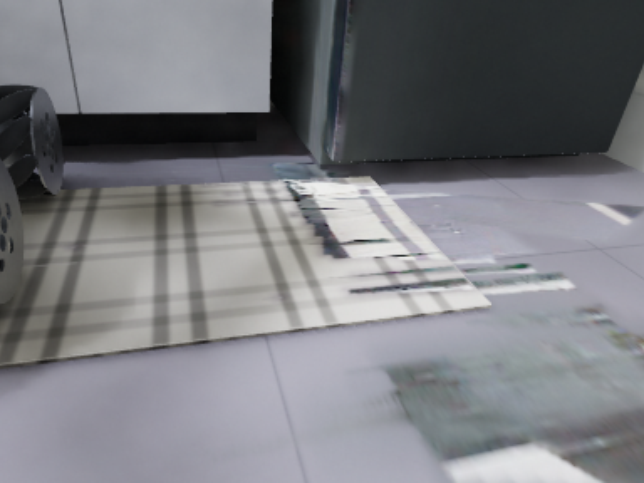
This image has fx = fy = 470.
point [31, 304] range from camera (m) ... 0.56
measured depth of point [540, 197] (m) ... 1.00
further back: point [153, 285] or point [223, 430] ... point [153, 285]
